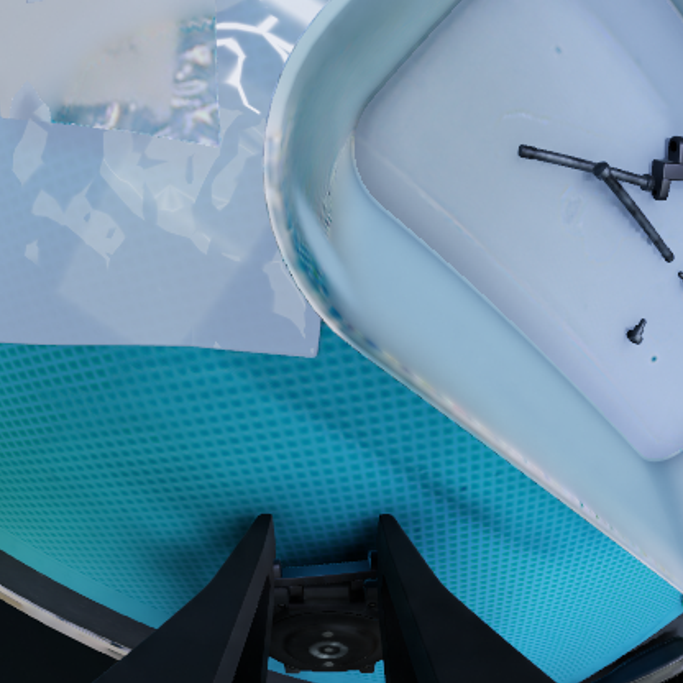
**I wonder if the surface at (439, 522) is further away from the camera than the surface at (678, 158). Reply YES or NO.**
YES

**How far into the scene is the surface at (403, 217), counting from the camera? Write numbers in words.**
seventy-eight millimetres

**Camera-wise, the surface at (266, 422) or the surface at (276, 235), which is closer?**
the surface at (276, 235)

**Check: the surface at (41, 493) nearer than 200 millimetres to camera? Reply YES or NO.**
YES

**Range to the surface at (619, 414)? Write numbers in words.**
ninety-eight millimetres

